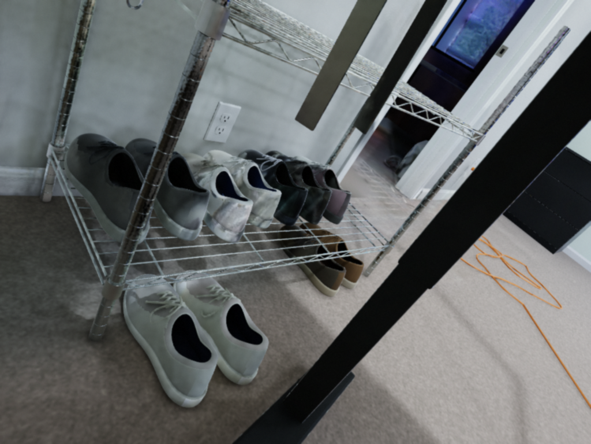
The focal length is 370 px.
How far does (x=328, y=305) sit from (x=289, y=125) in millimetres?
585

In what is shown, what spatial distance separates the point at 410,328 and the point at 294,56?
0.896 meters

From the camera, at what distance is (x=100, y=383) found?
609 mm

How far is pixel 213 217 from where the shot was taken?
2.670ft

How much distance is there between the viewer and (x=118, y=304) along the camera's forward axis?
73.7 centimetres

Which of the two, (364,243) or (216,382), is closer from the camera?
(216,382)

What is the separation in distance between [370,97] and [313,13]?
74.2 cm

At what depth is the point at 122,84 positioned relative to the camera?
809mm

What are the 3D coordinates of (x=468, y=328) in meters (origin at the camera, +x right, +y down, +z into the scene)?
(0.644, 0.396, 1.385)

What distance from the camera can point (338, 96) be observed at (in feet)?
4.157

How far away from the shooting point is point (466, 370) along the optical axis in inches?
45.74

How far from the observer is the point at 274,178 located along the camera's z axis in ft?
3.282

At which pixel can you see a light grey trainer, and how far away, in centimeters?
(166,326), 65.3 centimeters

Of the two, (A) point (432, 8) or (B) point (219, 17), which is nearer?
(A) point (432, 8)

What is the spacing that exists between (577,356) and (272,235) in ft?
5.097

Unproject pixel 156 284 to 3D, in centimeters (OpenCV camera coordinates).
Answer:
(-24.7, 11.1, 65.8)

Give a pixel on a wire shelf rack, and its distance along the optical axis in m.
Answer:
[178,115], 0.447 m

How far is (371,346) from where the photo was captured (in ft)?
1.812
